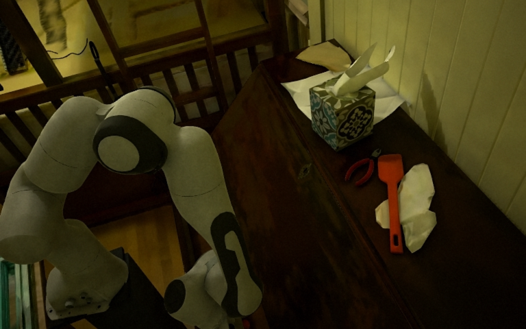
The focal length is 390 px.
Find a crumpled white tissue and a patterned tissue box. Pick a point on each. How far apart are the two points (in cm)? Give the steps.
Crumpled white tissue: pixel (414, 197), depth ~ 82.6 cm
Patterned tissue box: pixel (337, 128), depth ~ 89.3 cm
Offset across the image ~ 21.5 cm
Depth offset = 89.3 - 82.6 = 6.7 cm
Total distance = sqrt(offset across the image**2 + depth offset**2) = sqrt(21.5**2 + 6.7**2) = 22.5 cm
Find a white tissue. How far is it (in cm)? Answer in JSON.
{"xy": [348, 81], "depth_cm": 87.3}
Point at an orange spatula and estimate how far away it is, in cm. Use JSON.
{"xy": [392, 175], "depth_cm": 86.4}
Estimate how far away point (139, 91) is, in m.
0.72
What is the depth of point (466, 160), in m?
0.87
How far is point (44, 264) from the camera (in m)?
2.14
